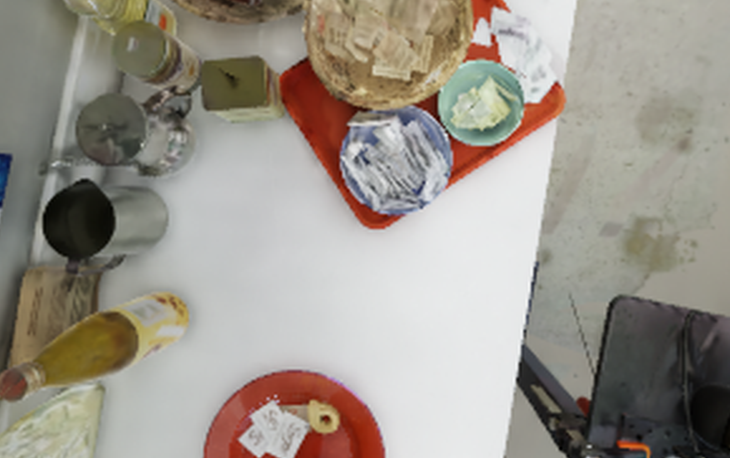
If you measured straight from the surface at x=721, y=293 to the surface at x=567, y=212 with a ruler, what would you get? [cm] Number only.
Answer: 57.1
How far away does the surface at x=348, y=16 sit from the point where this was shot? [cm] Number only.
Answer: 64.7
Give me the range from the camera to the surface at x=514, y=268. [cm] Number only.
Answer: 70.3
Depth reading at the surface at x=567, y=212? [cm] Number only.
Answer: 154.7
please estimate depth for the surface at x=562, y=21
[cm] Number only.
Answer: 67.3
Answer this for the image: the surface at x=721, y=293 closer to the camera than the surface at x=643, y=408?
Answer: nope
